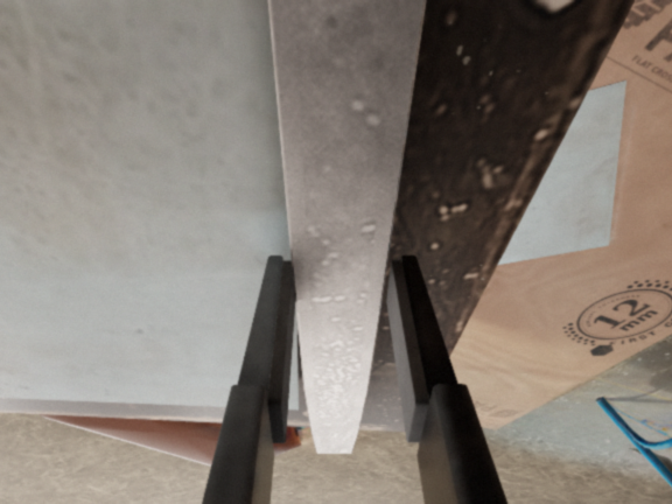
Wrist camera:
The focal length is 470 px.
How far off is the spot at pixel column 230, row 146 from whoever took this picture in mm?
approx. 123 millimetres
Order the spot at pixel column 82, row 84 and the spot at pixel column 216, row 222 by distance to the camera: which is closest?
the spot at pixel column 82, row 84
Please verify whether the lens is less than 50 millimetres from the grey steel flat file at column 333, row 131. Return a boolean.
false
The spot at pixel column 385, row 410 — depth in mm?
approx. 282 millimetres
